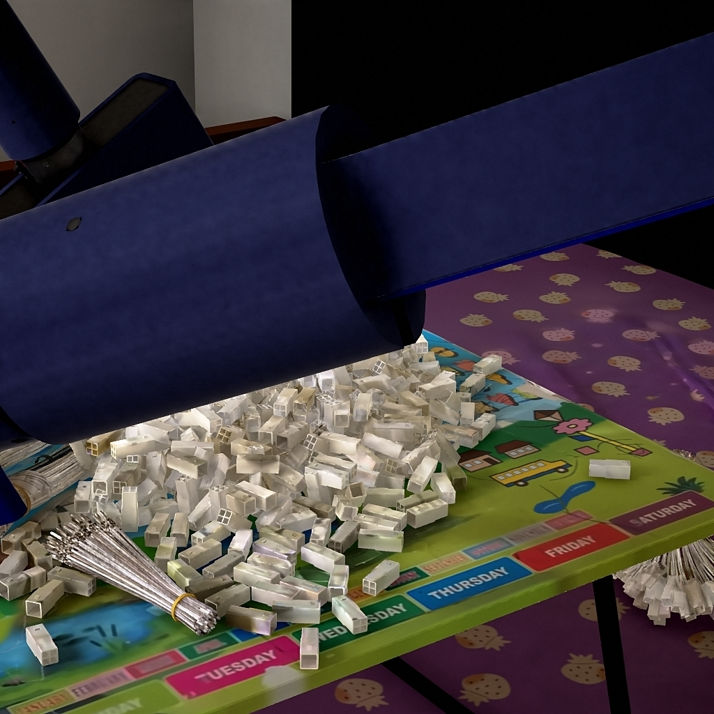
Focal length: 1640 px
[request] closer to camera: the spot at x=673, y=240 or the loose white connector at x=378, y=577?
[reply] the loose white connector at x=378, y=577
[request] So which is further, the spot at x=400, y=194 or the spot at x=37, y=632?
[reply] the spot at x=37, y=632
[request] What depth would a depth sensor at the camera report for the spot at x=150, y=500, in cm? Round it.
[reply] approx. 102 cm
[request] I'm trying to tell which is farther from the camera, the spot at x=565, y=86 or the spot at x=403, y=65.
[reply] the spot at x=403, y=65
